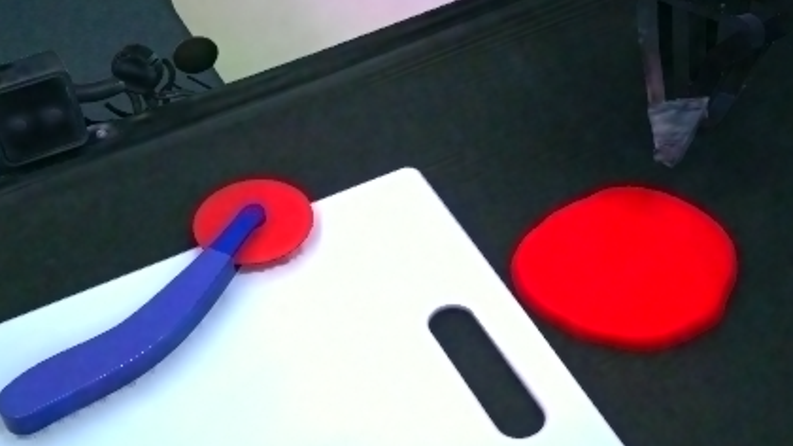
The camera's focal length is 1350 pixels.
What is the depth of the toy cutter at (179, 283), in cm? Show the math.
Real span ~ 18.2 cm
Edges: (6, 428), (294, 188)
Span in the image = sqrt((294 - 6)**2 + (428 - 188)**2) = 375 px
Distance = focal length * real span / span in the image = 1350 * 18.2 / 375 = 65.5 cm
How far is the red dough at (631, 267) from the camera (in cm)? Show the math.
Real span ~ 10.4 cm
Edges: (519, 244), (732, 289)
Span in the image = sqrt((732 - 519)**2 + (289 - 244)**2) = 218 px
Distance = focal length * real span / span in the image = 1350 * 10.4 / 218 = 64.4 cm
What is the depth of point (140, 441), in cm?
58.6
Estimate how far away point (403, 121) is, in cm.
73.7
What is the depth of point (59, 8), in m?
1.107
